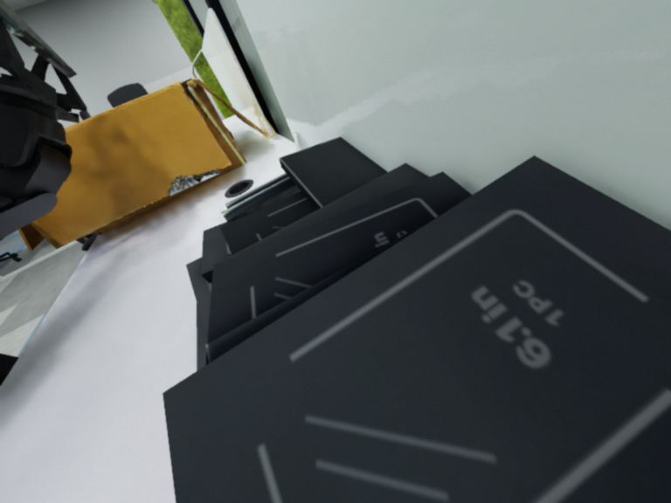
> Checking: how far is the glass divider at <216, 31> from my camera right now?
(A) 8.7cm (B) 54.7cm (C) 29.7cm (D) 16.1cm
B
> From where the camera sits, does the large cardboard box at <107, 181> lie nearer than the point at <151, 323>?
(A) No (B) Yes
A
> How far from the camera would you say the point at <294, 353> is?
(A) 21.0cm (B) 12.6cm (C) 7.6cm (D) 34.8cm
C
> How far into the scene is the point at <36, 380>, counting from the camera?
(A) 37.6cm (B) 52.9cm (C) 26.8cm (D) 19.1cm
C
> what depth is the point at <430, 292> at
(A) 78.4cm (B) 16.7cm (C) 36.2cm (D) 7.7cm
D
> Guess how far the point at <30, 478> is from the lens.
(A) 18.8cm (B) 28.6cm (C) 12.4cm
A
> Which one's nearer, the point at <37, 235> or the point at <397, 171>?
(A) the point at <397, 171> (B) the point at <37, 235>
A
